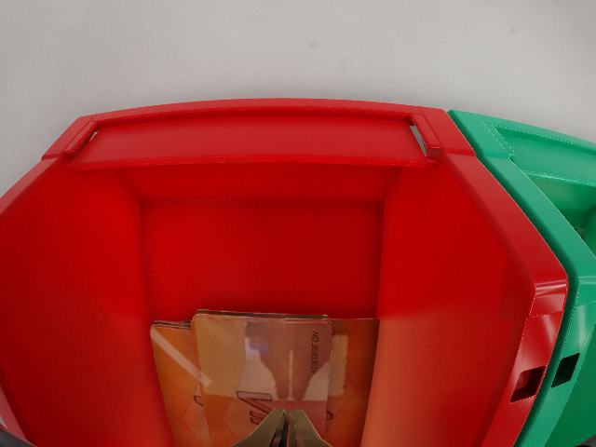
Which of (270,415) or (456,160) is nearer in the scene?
(456,160)

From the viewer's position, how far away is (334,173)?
9.4 cm

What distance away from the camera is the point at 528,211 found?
0.05m

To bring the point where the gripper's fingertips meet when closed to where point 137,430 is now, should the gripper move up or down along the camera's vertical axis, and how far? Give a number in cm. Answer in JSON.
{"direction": "down", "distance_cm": 1.8}

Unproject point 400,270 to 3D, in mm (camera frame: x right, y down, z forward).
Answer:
(32, 15, 91)

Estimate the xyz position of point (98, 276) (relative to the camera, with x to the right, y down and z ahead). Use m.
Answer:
(-0.065, 0.017, 0.083)

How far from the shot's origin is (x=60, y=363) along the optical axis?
0.06 meters

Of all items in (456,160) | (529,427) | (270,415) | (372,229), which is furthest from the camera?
(372,229)

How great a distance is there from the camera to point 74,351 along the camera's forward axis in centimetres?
6.7

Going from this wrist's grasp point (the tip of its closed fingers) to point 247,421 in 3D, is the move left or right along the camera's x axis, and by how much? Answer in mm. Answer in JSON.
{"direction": "left", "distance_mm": 19}

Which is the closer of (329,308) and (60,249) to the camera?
(60,249)

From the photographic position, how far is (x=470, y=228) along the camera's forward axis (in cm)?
5.1

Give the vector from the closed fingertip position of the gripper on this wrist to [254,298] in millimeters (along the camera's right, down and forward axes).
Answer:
(-13, -39, 16)

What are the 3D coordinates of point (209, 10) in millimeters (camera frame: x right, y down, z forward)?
(-38, -92, 105)

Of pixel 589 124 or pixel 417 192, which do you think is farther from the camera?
pixel 589 124

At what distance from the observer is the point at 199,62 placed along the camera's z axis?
0.11 metres

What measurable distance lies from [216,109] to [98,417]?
106 mm

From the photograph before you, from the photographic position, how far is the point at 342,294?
4.51 inches

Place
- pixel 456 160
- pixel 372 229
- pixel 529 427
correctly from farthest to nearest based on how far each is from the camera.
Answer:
pixel 372 229, pixel 456 160, pixel 529 427

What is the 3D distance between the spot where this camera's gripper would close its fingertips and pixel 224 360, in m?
0.03

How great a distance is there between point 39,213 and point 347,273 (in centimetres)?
10.4

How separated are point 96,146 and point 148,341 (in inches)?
3.37

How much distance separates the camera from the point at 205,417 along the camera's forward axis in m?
0.11

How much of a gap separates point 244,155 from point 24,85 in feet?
0.52

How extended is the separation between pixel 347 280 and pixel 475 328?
0.07 meters

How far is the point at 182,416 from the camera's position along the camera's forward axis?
11.6cm

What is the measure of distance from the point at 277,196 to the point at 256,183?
0.037ft
